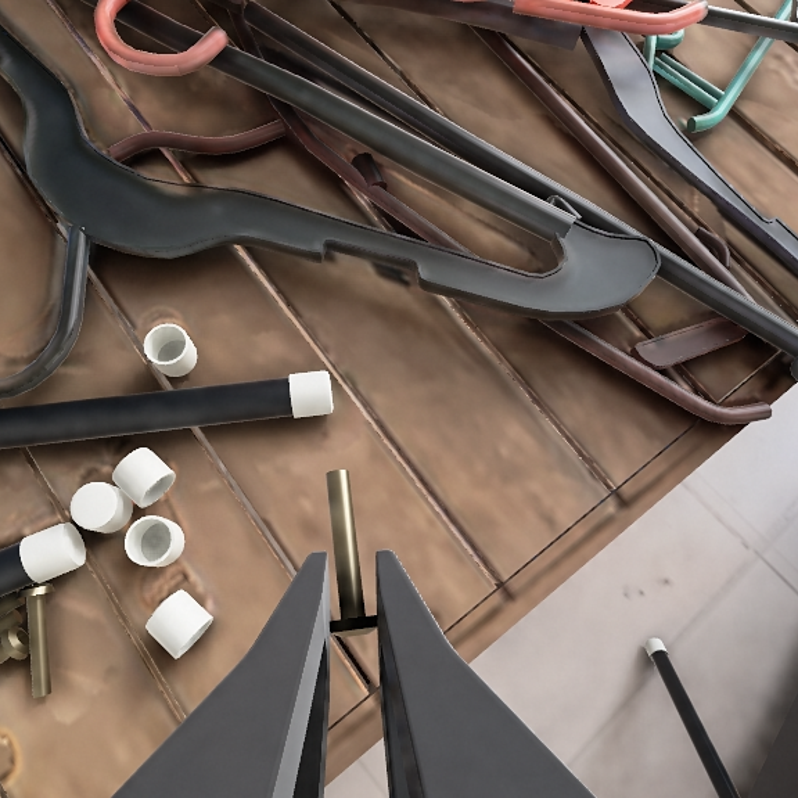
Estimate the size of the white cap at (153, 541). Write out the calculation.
True span ≈ 1.7 cm
Endpoints: (124, 541), (184, 541)
Apparent span = 184 - 124 = 60 px
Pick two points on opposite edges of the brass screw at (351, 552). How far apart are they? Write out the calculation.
True span ≈ 2.9 cm
Endpoints: (350, 481), (354, 635)
Apparent span = √((354 - 350)² + (635 - 481)²) = 154 px
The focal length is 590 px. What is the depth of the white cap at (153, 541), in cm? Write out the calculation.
Depth = focal length · true span / apparent span = 590 · 1.7 / 60 = 16.7 cm
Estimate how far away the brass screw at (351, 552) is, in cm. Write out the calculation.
Depth = focal length · true span / apparent span = 590 · 2.9 / 154 = 11.1 cm
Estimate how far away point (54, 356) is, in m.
0.189
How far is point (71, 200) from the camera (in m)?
0.208
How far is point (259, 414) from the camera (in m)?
0.191
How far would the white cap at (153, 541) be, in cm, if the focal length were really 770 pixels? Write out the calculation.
Depth = focal length · true span / apparent span = 770 · 1.7 / 60 = 21.8 cm
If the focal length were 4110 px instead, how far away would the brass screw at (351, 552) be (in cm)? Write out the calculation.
Depth = focal length · true span / apparent span = 4110 · 2.9 / 154 = 77.4 cm
